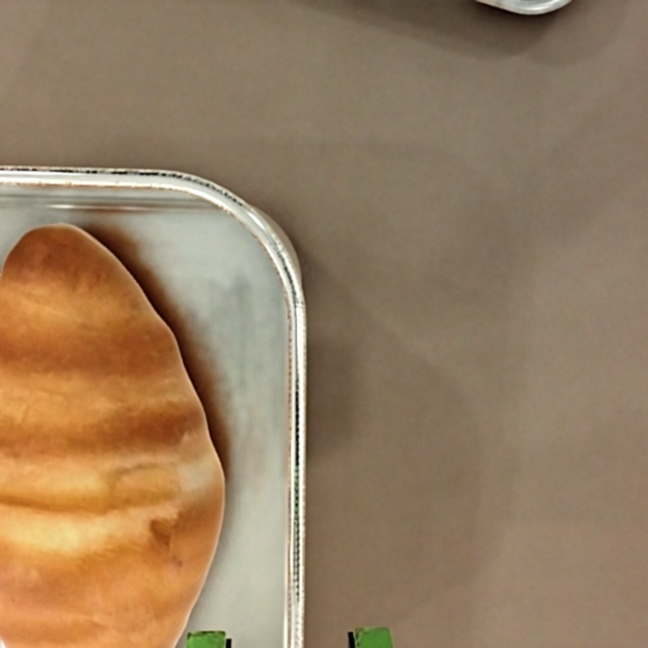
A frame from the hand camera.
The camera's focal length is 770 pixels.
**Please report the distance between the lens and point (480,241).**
20.3 cm

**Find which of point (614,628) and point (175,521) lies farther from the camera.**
point (614,628)

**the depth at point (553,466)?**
21.5 cm

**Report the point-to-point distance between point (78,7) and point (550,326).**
15.1 cm

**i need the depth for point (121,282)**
19.6 cm

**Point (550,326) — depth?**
20.6 cm

